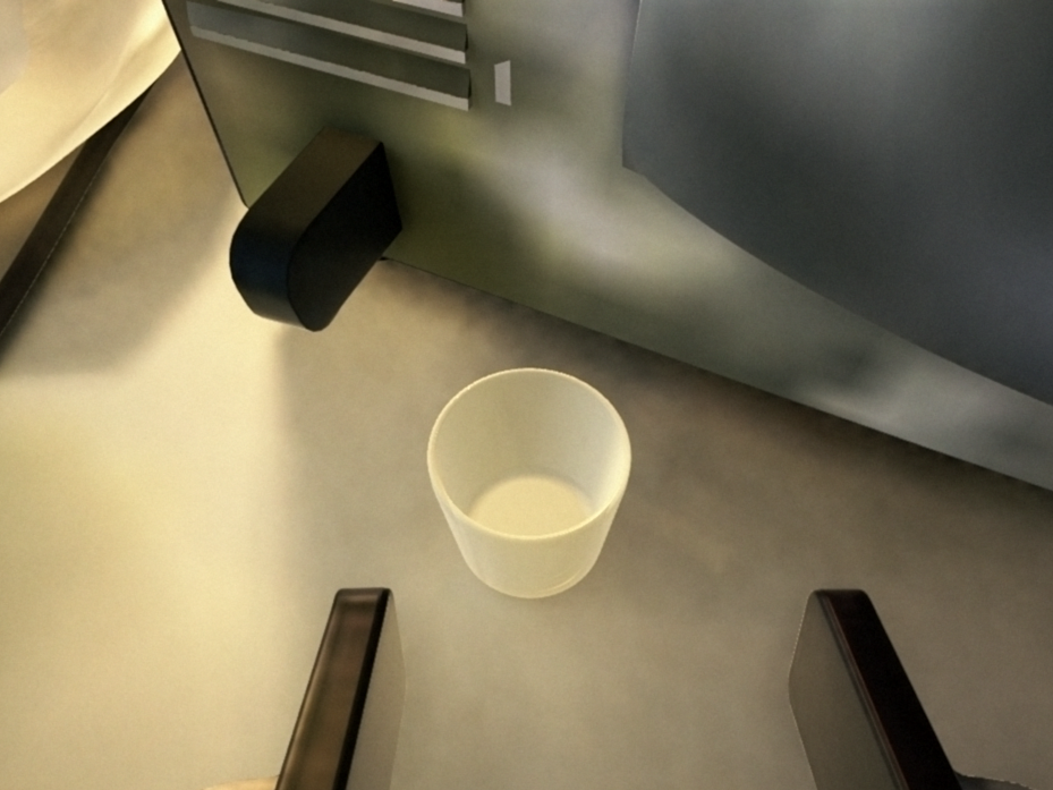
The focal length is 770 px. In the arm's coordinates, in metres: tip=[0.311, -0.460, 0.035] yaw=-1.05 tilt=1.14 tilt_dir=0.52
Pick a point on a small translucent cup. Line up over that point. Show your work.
Small translucent cup: at (548, 524)
Where the gripper would land: (575, 707)
Error right in the image ≈ -0.005 m
Error up in the image ≈ 0.041 m
Image right, in the arm's axes = (cos(yaw), sin(yaw)) = (cos(-1.05), sin(-1.05)) = (0.498, -0.867)
Image up, in the arm's axes = (-sin(yaw), cos(yaw)) = (0.867, 0.498)
Move = error right · image right + error up · image up = -0.005 · (0.498, -0.867) + 0.041 · (0.867, 0.498) = (0.033, 0.025) m
New position = tip + move = (0.311, -0.460) + (0.033, 0.025) = (0.344, -0.435) m
Length of the move = √(0.033² + 0.025²) = 0.041 m
Lined up before moving (within 0.02 m)? 0.041 ≥ 0.02, so no
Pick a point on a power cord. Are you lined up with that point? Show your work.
Power cord: at (37, 252)
Where the gripper would land: (575, 707)
Error right in the image ≈ -0.152 m
Error up in the image ≈ 0.127 m
Image right, in the arm's axes = (cos(yaw), sin(yaw)) = (cos(-1.05), sin(-1.05)) = (0.498, -0.867)
Image up, in the arm's axes = (-sin(yaw), cos(yaw)) = (0.867, 0.498)
Move = error right · image right + error up · image up = -0.152 · (0.498, -0.867) + 0.127 · (0.867, 0.498) = (0.034, 0.195) m
New position = tip + move = (0.311, -0.460) + (0.034, 0.195) = (0.345, -0.265) m
Length of the move = √(0.034² + 0.195²) = 0.198 m
Lined up (within 0.02 m)? 0.198 ≥ 0.02, so no
